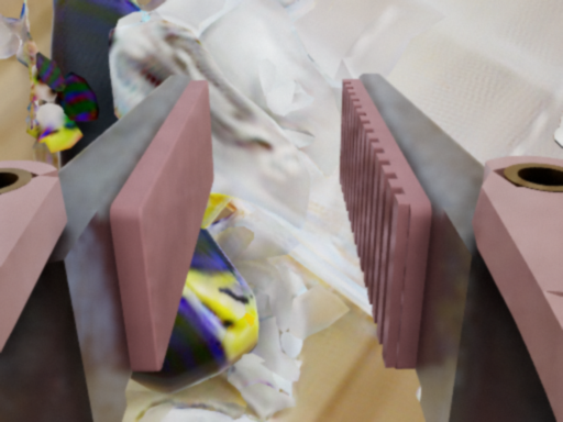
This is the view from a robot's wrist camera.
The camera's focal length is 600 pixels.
Please identify which of the spot at pixel (379, 110) and the spot at pixel (70, 98) is nearest the camera. The spot at pixel (379, 110).
How far from the camera would you say the spot at pixel (352, 39) is, in inches? A rough figure will do. ~6 inches.
Range to the spot at pixel (62, 243), in inches? A rough figure will do. ~2 inches.
